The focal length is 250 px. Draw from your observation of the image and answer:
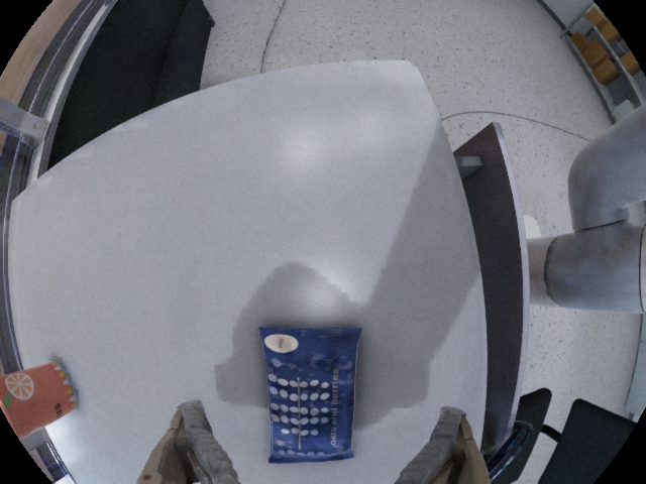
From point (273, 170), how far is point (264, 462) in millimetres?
236

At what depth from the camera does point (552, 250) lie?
0.342m

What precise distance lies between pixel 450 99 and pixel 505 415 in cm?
143.1

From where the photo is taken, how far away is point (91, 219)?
0.169 metres

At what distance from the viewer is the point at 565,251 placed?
0.305m

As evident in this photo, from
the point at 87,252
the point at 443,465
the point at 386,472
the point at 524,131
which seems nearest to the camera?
the point at 443,465

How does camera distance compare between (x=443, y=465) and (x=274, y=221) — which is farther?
(x=274, y=221)

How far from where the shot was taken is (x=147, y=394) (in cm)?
15.2

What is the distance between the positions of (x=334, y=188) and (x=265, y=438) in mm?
199

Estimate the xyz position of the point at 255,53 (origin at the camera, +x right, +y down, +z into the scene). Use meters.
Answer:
(-0.396, -1.110, 1.146)

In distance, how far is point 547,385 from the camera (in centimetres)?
92.2

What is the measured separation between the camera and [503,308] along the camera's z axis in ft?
1.044

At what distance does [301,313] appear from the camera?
0.161 m

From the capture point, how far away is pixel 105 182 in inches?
6.81

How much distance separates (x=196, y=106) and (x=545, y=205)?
1659 millimetres

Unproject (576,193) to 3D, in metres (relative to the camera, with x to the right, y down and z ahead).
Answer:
(0.421, -0.081, 0.255)

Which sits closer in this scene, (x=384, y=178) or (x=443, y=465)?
(x=443, y=465)
